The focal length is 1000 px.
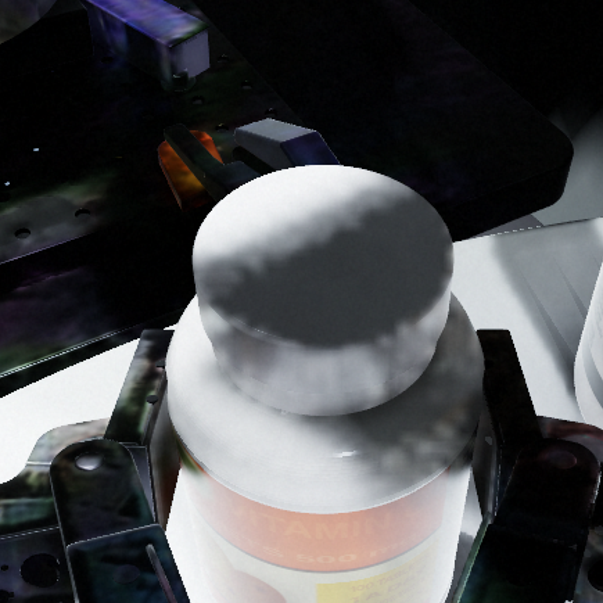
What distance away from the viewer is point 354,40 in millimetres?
533

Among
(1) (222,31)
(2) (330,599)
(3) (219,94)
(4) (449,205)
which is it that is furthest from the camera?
(1) (222,31)

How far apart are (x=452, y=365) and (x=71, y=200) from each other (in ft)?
0.962

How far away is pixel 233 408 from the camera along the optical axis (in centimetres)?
15.5

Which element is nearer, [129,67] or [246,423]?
[246,423]

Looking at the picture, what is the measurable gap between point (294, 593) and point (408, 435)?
0.042 metres

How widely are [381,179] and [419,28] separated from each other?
0.407 meters

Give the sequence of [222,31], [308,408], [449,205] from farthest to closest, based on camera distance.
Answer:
[222,31] > [449,205] > [308,408]

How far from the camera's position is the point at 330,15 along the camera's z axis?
0.550 meters

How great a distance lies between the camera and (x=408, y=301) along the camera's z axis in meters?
0.142

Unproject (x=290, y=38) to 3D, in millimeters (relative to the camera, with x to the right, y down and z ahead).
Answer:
(-6, -141, 534)

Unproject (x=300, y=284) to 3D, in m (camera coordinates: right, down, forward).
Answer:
(0.000, -0.002, 0.145)

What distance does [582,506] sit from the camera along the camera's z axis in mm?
132

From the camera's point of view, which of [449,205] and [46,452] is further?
[449,205]

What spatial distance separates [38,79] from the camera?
48.2 centimetres

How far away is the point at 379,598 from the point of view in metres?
0.179

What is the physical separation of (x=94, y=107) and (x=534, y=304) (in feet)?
0.872

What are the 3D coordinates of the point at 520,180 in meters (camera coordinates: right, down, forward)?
(0.100, -0.055, 0.456)

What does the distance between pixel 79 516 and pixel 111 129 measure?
34.6 centimetres

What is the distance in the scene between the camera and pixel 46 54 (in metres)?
0.482

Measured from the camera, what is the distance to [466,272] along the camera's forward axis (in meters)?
0.284

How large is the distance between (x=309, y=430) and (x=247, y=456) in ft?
0.034

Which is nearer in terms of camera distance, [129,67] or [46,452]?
[46,452]
